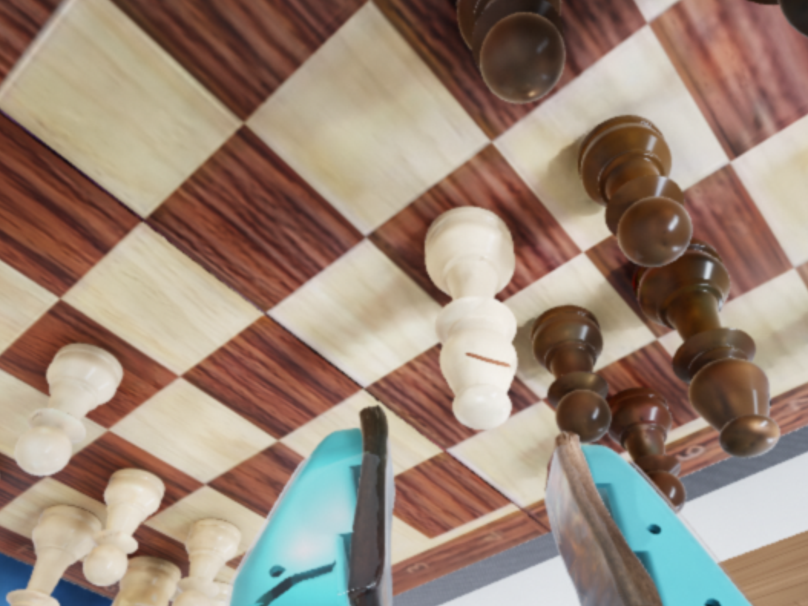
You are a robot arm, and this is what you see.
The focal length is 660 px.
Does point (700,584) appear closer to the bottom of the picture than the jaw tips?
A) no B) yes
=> B
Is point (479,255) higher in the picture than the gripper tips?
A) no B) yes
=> B
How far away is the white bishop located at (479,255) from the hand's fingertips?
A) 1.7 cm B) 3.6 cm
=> B
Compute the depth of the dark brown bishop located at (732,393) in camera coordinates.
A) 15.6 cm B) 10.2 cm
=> B
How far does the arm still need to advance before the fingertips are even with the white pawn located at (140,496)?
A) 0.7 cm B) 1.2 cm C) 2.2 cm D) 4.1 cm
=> D
